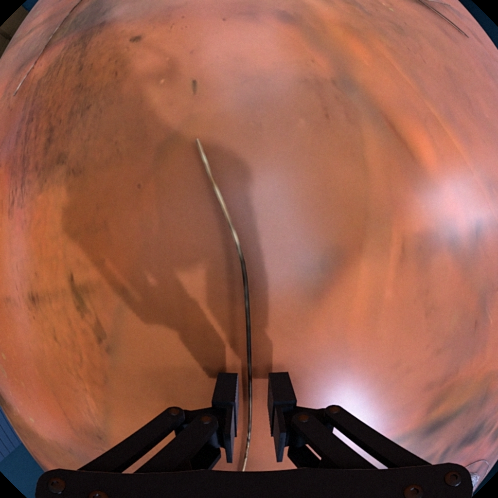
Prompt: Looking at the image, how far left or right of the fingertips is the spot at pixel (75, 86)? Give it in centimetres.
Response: 11.0 centimetres left

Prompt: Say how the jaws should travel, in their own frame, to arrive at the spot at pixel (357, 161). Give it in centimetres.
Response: 4.7 centimetres right, 9.7 centimetres up, 0.8 centimetres forward

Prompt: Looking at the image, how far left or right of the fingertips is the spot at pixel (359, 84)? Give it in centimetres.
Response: 5.7 centimetres right

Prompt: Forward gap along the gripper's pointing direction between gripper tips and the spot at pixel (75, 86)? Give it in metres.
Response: 0.007 metres

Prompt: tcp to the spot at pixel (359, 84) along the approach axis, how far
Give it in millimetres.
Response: 8 millimetres

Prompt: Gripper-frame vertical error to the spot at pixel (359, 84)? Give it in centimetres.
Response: 14.4 centimetres up

